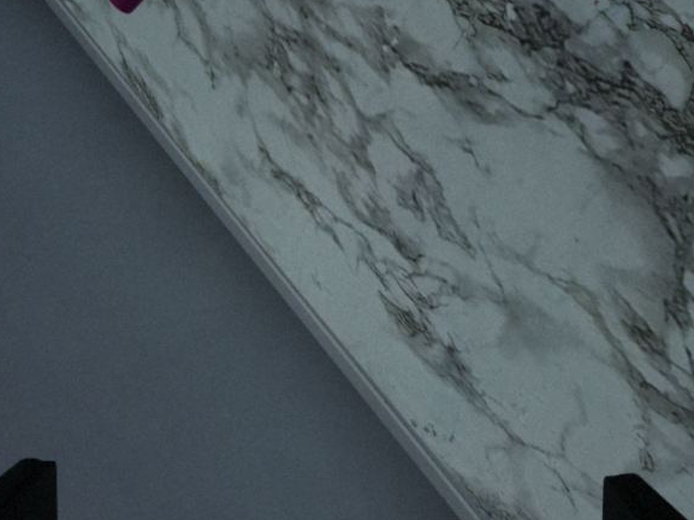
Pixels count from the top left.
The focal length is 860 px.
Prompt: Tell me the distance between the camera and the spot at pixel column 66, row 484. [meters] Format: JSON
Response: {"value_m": 0.545}

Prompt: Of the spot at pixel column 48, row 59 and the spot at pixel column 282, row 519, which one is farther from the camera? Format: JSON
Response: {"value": "spot at pixel column 48, row 59"}

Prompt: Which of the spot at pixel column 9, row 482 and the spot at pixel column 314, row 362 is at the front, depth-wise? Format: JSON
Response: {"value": "spot at pixel column 9, row 482"}

